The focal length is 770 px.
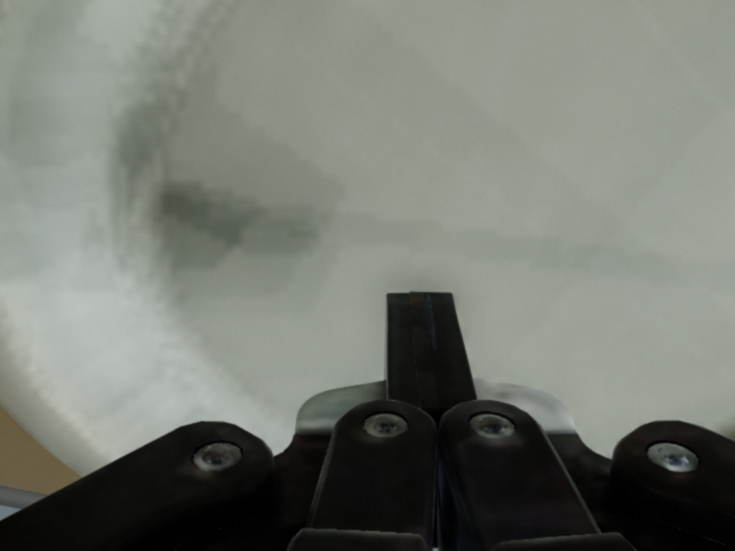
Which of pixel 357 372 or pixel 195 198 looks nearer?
pixel 195 198

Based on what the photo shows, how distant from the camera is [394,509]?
73 millimetres

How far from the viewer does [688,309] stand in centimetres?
15.7

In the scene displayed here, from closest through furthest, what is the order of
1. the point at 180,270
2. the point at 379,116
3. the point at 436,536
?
the point at 436,536, the point at 379,116, the point at 180,270

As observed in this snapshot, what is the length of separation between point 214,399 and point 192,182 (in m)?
0.058

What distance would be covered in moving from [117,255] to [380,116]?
55 millimetres

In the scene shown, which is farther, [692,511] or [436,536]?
[436,536]

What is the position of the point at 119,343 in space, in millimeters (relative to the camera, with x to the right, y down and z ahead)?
(-49, 13, 153)

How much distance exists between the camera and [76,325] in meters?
0.144

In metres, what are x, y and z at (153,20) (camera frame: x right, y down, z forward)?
(-0.031, -0.036, 0.111)

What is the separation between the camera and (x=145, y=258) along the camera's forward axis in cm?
14.5

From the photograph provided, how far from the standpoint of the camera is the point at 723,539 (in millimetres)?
75

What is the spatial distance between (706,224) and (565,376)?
4.7 centimetres

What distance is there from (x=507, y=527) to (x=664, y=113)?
0.081 m

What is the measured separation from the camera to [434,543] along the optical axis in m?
0.102

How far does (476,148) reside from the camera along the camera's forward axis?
0.425 ft

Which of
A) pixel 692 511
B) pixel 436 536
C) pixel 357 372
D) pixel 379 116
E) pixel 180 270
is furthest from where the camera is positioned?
pixel 357 372

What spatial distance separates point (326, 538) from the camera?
0.211 feet

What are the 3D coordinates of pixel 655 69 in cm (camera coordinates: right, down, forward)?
(4.5, -3.2, 12.0)

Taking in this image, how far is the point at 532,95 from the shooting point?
0.123 meters

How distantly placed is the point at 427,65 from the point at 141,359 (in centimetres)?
8.4

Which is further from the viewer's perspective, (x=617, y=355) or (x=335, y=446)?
(x=617, y=355)
